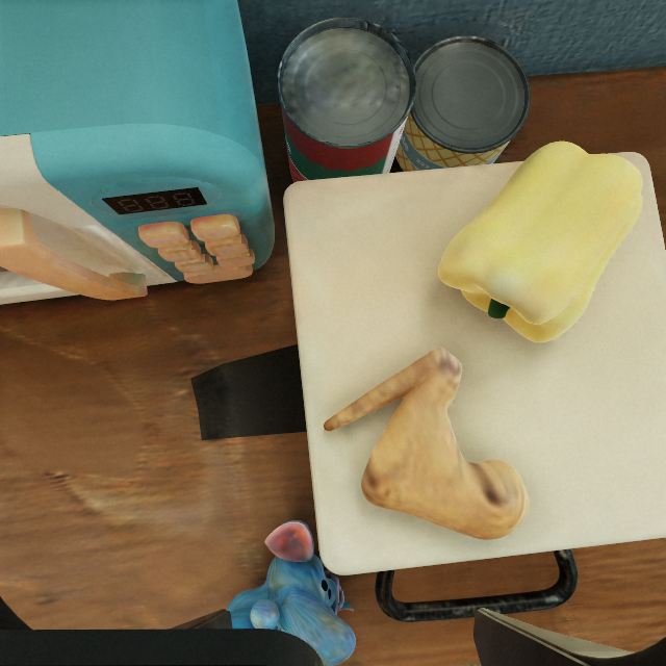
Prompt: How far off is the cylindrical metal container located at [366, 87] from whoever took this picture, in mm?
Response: 215 millimeters.

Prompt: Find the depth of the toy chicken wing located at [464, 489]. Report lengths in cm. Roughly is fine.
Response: 15 centimeters.

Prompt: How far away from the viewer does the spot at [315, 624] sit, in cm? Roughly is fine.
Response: 22 centimeters.

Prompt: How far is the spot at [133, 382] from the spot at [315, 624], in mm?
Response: 163 millimeters.

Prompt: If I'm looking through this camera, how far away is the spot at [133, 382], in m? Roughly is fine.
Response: 0.27 meters.

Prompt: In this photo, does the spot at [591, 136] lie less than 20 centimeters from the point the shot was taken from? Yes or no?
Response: No.

